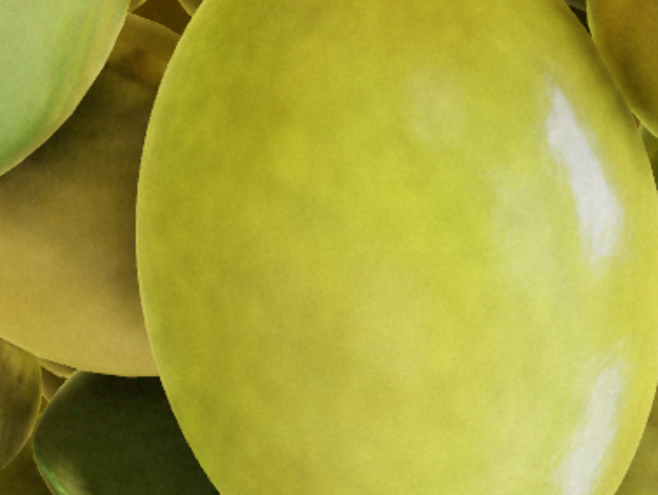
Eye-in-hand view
Need depth of the surface at 554,438 from the camera. (Unit: cm) Round it. Return JSON. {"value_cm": 15}
What's the length of the vector from the light green lemon located at 481,323 to the surface at 281,211 (cm)? Round it. Return JSON. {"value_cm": 2}
Assess if the light green lemon located at 481,323 is at a larger distance from the camera than the surface at 655,454. Return JSON. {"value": false}
Could you estimate how far the surface at 94,309 is from the camera (cm)? Round it. Return JSON. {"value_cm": 19}
